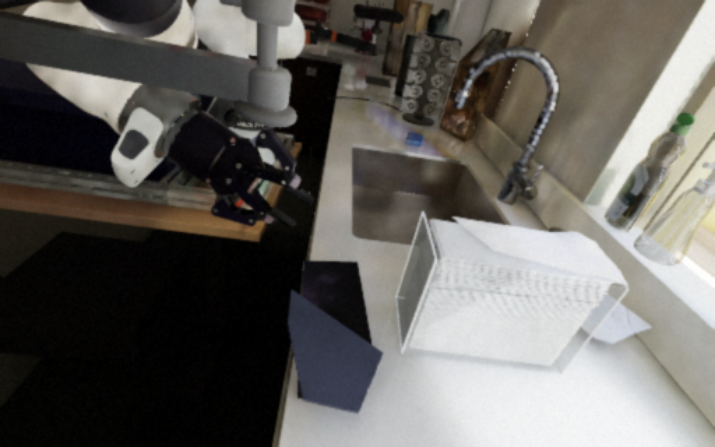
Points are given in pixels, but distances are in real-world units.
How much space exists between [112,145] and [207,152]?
586 mm

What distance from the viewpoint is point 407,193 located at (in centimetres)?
130.0

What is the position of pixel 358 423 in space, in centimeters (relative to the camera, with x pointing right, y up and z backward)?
(0.1, -23.4, -40.8)

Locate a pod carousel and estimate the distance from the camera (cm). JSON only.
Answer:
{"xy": [423, 69], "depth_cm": 142.8}

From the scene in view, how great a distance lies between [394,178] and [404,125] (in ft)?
1.109

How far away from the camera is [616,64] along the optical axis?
2.559 feet

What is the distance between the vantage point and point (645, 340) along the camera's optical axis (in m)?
0.600

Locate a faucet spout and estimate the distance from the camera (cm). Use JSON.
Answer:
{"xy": [527, 56], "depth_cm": 81.9}

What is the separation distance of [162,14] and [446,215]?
40.21 inches

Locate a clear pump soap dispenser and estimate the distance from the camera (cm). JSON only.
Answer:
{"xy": [677, 228], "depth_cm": 60.7}

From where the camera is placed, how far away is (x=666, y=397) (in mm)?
516

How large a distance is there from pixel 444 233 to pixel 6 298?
1410 mm

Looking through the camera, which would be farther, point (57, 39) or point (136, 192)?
point (136, 192)

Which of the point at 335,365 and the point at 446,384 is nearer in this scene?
the point at 335,365

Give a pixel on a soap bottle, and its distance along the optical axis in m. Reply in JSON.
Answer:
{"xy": [648, 175], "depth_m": 0.664}

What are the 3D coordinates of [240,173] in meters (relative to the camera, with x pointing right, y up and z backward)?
(-0.148, 0.063, -0.442)

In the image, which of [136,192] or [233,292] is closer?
[136,192]

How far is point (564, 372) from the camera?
52.3 cm

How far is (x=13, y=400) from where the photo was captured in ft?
3.723

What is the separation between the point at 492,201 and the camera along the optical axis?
100.6cm

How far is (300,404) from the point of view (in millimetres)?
416

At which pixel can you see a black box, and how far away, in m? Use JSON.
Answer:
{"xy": [333, 299], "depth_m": 0.483}
